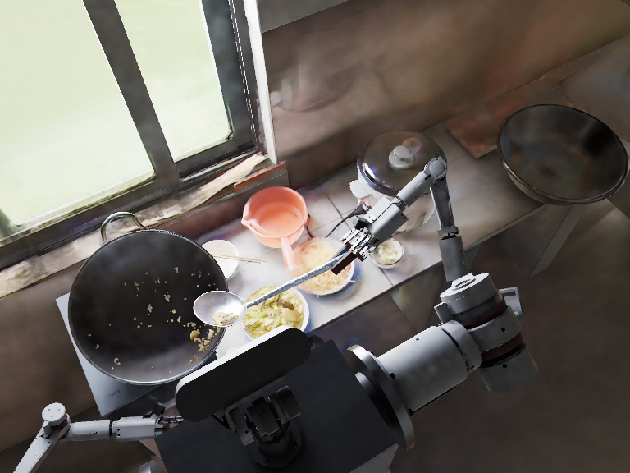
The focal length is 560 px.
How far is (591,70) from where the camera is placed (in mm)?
2040

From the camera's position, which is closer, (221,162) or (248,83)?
(248,83)

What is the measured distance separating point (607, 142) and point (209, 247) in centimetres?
124.9

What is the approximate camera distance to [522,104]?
6.183ft

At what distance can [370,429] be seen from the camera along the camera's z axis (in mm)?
715

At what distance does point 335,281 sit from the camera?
1525mm

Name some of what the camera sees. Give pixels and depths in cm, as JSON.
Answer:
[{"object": "long steel ladle", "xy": [219, 301], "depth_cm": 125.6}, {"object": "window", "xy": [84, 236], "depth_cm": 151.9}, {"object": "dark round container", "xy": [587, 160], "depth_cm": 176.4}, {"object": "pink plastic dipper", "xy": [271, 220], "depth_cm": 168.7}, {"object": "wok", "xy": [168, 273], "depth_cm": 137.5}]

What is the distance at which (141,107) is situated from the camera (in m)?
1.326

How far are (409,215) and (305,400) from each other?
905mm

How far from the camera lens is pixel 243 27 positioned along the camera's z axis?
4.215 ft

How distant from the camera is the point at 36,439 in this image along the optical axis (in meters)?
1.170

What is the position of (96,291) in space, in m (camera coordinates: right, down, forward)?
(-0.515, 0.130, 1.311)

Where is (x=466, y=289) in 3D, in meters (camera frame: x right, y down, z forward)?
(0.230, 0.080, 0.846)

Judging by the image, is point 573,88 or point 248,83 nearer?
point 248,83

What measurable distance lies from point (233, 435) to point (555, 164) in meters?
1.452

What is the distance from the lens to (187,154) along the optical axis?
158.1 centimetres

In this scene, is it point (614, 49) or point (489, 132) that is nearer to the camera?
point (489, 132)

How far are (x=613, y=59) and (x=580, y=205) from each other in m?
0.578
